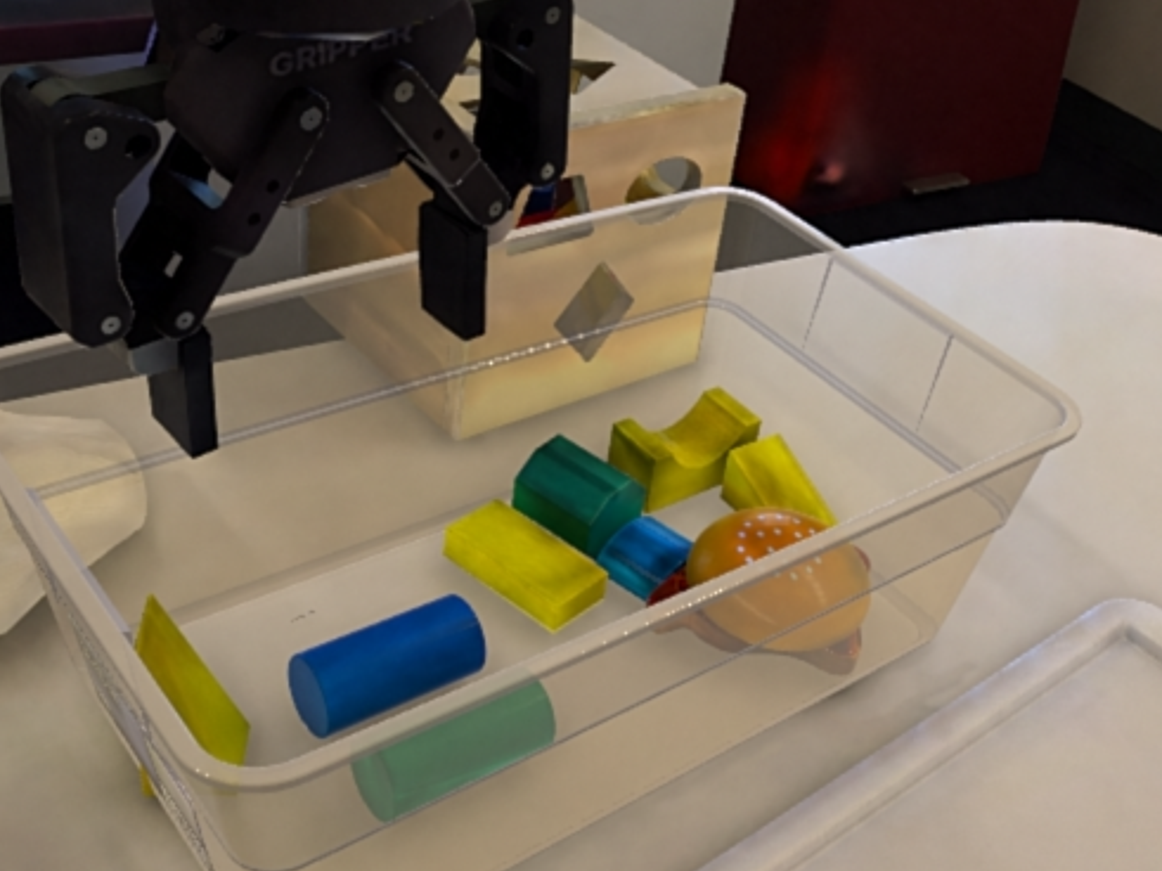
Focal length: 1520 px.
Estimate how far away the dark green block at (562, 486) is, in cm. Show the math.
Physical size ≈ 4.6 cm
Opposite edges: (525, 463), (624, 526)
Size in the image = √((624 − 525)² + (526 − 463)²) = 117 px
Depth = focal length × physical size / size in the image = 1520 × 4.6 / 117 = 59.8 cm
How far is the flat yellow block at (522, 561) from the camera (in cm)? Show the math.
Physical size ≈ 6.2 cm
Opposite edges: (459, 518), (588, 607)
Size in the image = √((588 − 459)² + (607 − 518)²) = 157 px
Depth = focal length × physical size / size in the image = 1520 × 6.2 / 157 = 60.0 cm
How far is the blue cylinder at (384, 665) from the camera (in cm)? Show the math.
Physical size ≈ 6.6 cm
Opposite edges: (293, 702), (482, 627)
Size in the image = √((482 − 293)² + (702 − 627)²) = 203 px
Depth = focal length × physical size / size in the image = 1520 × 6.6 / 203 = 49.4 cm
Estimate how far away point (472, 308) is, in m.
0.436
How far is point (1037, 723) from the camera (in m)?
0.562
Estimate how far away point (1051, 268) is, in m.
0.900
